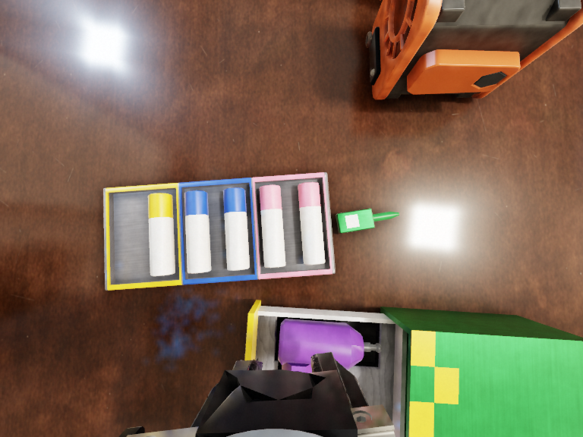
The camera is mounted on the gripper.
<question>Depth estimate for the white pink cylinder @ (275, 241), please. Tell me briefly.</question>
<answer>Close to 7.8 inches.</answer>
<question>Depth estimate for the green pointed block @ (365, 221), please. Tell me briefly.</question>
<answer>Close to 8.3 inches.</answer>
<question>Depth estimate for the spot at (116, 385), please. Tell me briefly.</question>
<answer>Close to 8.2 inches.</answer>
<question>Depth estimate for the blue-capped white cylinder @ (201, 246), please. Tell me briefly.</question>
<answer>Close to 7.8 inches.</answer>
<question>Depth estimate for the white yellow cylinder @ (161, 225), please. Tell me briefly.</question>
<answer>Close to 7.8 inches.</answer>
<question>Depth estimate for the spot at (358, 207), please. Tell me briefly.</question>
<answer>Close to 8.7 inches.</answer>
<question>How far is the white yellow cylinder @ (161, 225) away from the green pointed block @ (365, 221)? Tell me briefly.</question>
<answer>Looks like 6.1 inches.</answer>
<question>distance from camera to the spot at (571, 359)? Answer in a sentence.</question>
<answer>It's roughly 6.1 inches from the lens.</answer>
